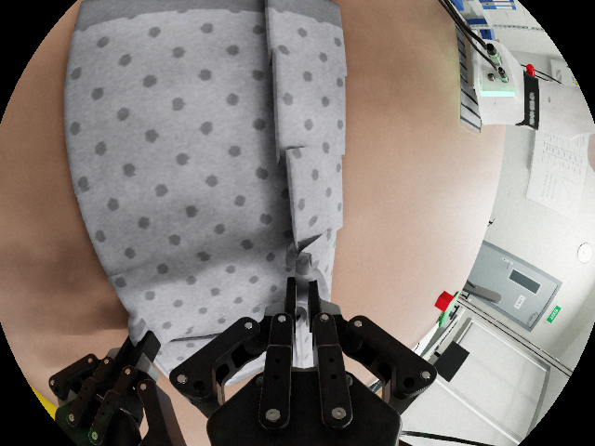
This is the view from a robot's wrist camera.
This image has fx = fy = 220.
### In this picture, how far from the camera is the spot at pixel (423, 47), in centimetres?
19.2cm

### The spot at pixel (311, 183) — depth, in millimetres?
155mm

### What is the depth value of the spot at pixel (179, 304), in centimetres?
15.1cm

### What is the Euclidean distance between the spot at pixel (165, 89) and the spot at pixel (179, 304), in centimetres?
15.8cm

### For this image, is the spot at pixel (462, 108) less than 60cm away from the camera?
yes

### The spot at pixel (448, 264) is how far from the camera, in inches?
21.1in

